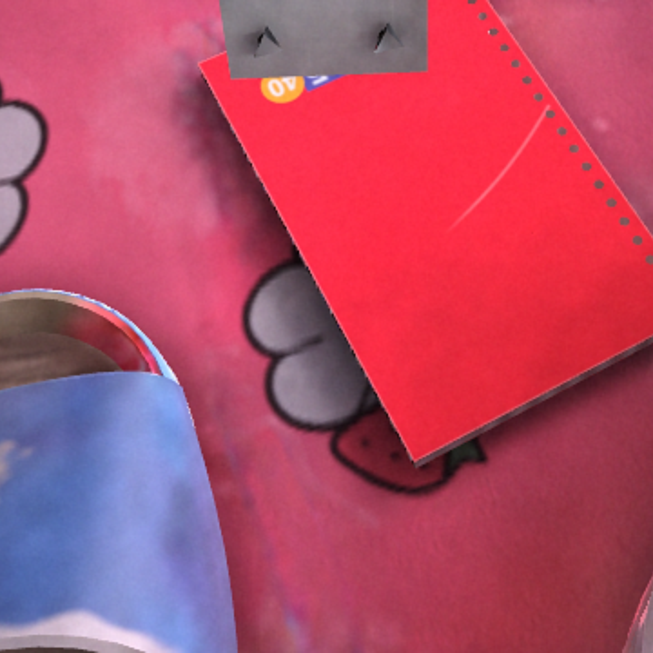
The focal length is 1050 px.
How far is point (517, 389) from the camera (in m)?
0.25
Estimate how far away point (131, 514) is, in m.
0.20
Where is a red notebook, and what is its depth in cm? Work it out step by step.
Position in the image: (461, 300)
Opposite edges: (306, 268), (573, 123)
Size in the image = sqrt((573 - 306)^2 + (268 - 123)^2) = 304 px
True size ≈ 8.0 cm
Depth = focal length * true size / size in the image = 1050 * 8.0 / 304 = 27.6 cm
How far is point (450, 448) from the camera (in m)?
0.25
